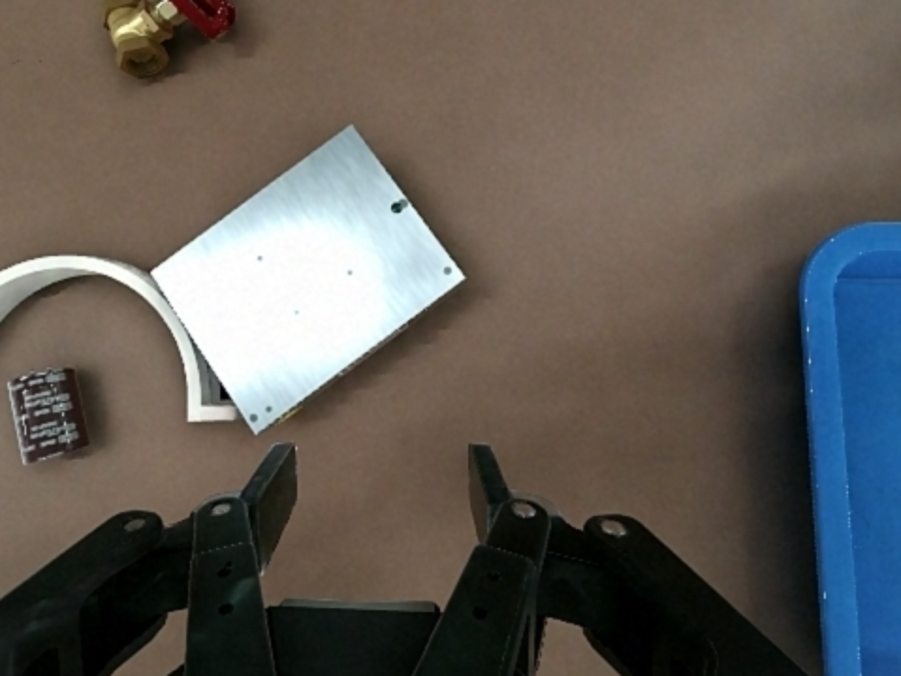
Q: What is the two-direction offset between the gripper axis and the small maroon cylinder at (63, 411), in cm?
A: 17.9 cm to the left, then 1.1 cm down
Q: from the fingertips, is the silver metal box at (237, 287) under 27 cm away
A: yep
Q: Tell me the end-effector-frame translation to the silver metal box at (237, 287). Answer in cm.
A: 7.9 cm to the left, then 5.7 cm up, then 7.0 cm forward
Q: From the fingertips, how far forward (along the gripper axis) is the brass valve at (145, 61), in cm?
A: 13.5 cm
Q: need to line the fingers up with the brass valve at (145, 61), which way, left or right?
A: left
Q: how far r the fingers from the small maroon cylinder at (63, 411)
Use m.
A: 0.194 m
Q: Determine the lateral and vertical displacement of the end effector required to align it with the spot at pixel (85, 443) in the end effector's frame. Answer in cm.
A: 17.2 cm to the left, then 3.1 cm down
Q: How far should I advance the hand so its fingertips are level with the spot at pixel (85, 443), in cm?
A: 7.7 cm
